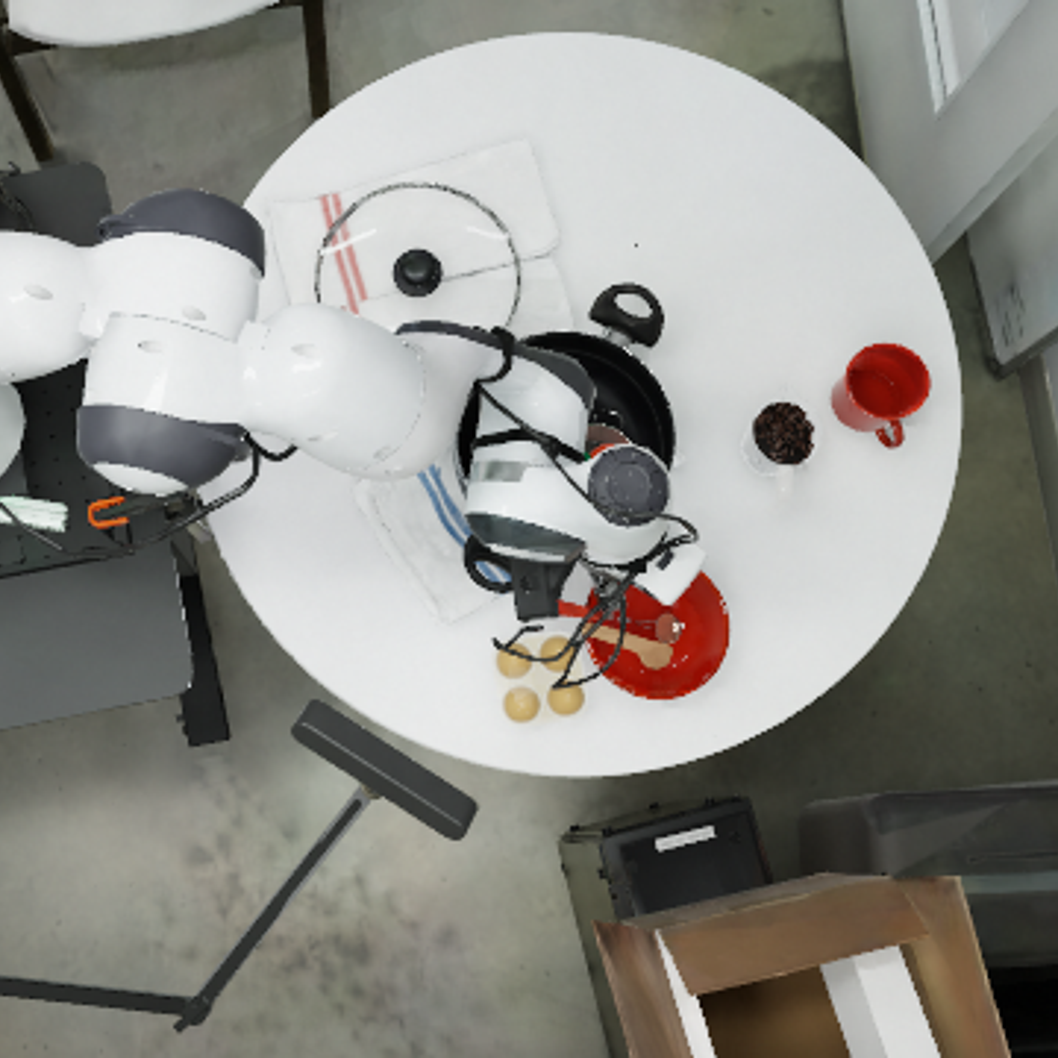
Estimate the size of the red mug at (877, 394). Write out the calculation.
True size ≈ 11.0 cm
Endpoints: (857, 431), (905, 346)
Apparent size = sqrt((905 - 857)^2 + (431 - 346)^2) = 98 px
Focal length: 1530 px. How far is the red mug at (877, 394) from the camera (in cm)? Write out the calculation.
Distance from the camera = focal length * true size / apparent size = 1530 * 11.0 / 98 = 171.7 cm
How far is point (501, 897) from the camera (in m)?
2.362
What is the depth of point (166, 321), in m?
1.044
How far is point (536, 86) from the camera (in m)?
1.874
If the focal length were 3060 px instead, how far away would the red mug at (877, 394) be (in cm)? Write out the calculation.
Distance from the camera = focal length * true size / apparent size = 3060 * 11.0 / 98 = 343.5 cm
